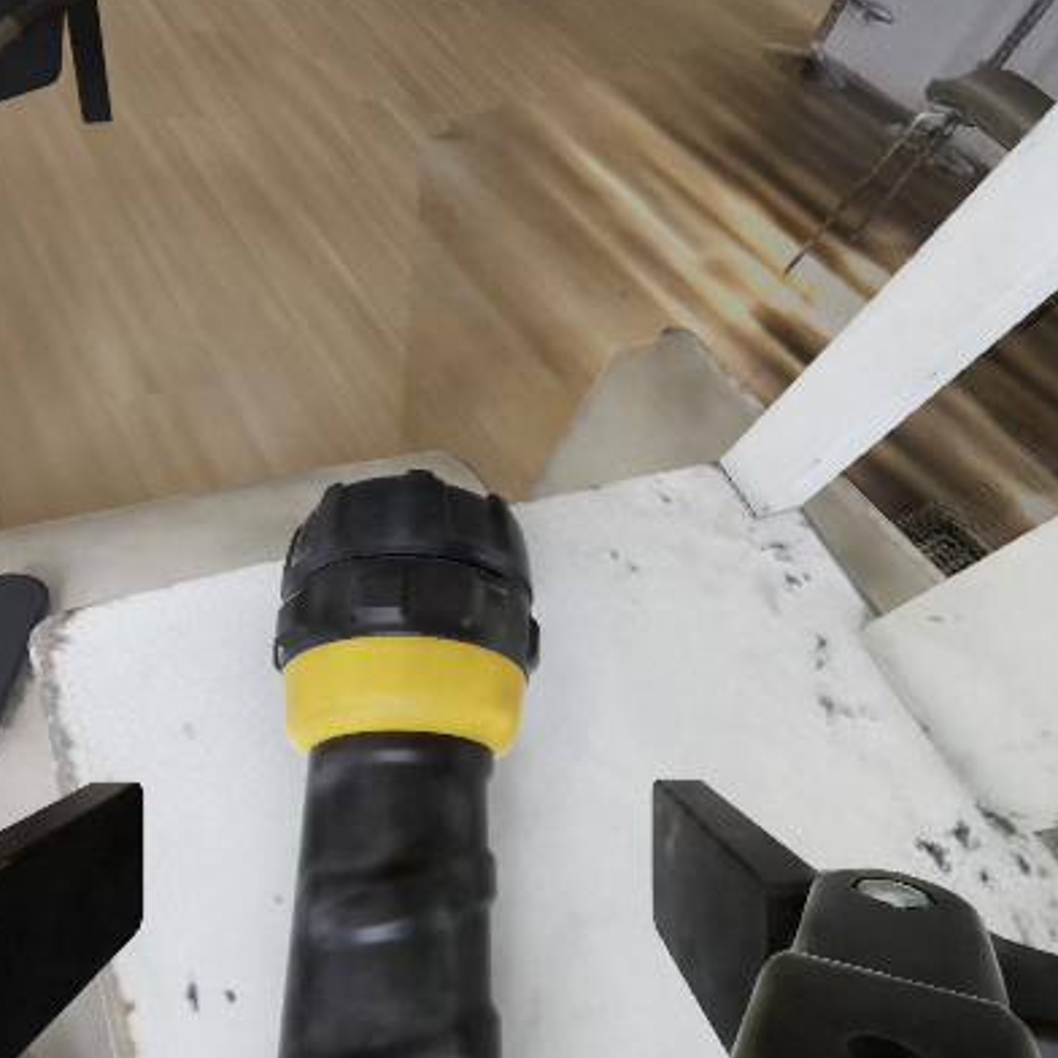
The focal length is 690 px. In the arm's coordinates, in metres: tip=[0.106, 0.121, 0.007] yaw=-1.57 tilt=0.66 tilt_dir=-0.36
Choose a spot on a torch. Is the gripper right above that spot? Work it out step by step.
Torch: at (363, 1032)
Going straight down, the gripper lands at: (368, 874)
Error right in the picture ≈ 0.001 m
Error up in the picture ≈ -0.026 m
Picture right, in the arm's axes = (cos(yaw), sin(yaw)) = (cos(-1.57), sin(-1.57)) = (0.001, -1.000)
Picture up, in the arm's axes = (-sin(yaw), cos(yaw)) = (1.000, 0.001)
Move = error right × picture right + error up × picture up = 0.001 × (0.001, -1.000) + (-0.026) × (1.000, 0.001) = (-0.026, -0.001) m
Target = tip + move = (0.106, 0.121) + (-0.026, -0.001) = (0.080, 0.120) m
Length of the move = √((-0.026)² + (-0.001)²) = 0.026 m
Lined up (within 0.02 m)? 0.026 ≥ 0.02, so no
